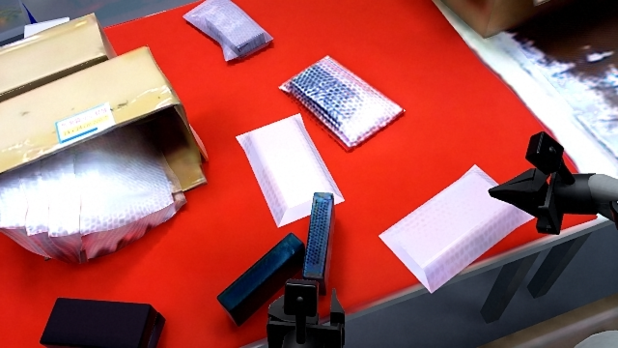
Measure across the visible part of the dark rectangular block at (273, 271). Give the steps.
True span: about 15.7 cm
Endpoints: (226, 313), (304, 244)
Apparent span = sqrt((304 - 226)^2 + (313 - 244)^2) = 104 px
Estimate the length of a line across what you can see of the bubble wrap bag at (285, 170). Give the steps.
True span: about 12.7 cm
Endpoints: (258, 183), (319, 155)
Apparent span = sqrt((319 - 258)^2 + (183 - 155)^2) = 67 px
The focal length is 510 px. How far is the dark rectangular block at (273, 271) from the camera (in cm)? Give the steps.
Distance from the camera = focal length * true span / apparent span = 510 * 15.7 / 104 = 77.0 cm
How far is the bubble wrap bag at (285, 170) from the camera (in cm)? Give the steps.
Distance from the camera = focal length * true span / apparent span = 510 * 12.7 / 67 = 96.7 cm
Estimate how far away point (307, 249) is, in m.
0.789
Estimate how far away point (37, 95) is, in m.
0.900
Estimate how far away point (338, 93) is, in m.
1.031
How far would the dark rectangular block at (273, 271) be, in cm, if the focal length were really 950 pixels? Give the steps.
Distance from the camera = focal length * true span / apparent span = 950 * 15.7 / 104 = 143.4 cm
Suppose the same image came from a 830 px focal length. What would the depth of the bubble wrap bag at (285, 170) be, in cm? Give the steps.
Distance from the camera = focal length * true span / apparent span = 830 * 12.7 / 67 = 157.3 cm
